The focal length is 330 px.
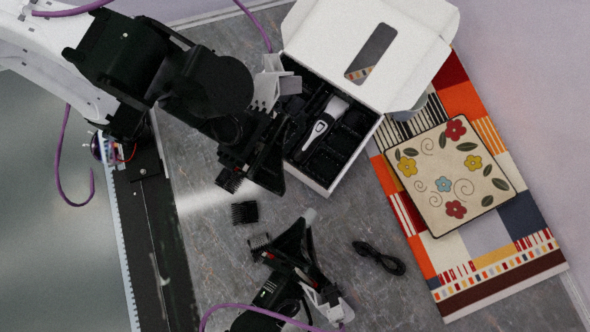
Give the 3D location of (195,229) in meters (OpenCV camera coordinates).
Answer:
(-0.205, 0.131, 0.675)

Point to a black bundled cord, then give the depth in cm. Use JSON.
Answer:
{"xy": [363, 248], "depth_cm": 65.9}

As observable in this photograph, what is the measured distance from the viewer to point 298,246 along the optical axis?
50.8 centimetres

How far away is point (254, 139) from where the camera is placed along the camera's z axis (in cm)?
42.1

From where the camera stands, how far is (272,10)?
2.706ft

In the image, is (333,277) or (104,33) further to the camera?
(333,277)

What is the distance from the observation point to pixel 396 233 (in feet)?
2.226

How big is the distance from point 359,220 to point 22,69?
24.17 inches

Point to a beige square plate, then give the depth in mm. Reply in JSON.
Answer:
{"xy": [447, 161], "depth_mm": 713}

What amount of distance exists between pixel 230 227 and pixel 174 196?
138 millimetres

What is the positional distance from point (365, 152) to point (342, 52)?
0.725ft

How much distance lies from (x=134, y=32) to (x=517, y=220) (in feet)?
2.509

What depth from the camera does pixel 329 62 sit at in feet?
2.304

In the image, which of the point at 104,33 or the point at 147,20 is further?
the point at 147,20

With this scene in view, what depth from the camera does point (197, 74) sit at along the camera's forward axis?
11.90 inches

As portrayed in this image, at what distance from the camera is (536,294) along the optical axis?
25.57 inches

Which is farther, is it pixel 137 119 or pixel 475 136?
pixel 475 136

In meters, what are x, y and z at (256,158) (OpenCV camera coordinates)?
(-0.050, -0.009, 0.419)

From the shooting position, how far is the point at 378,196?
0.699 metres
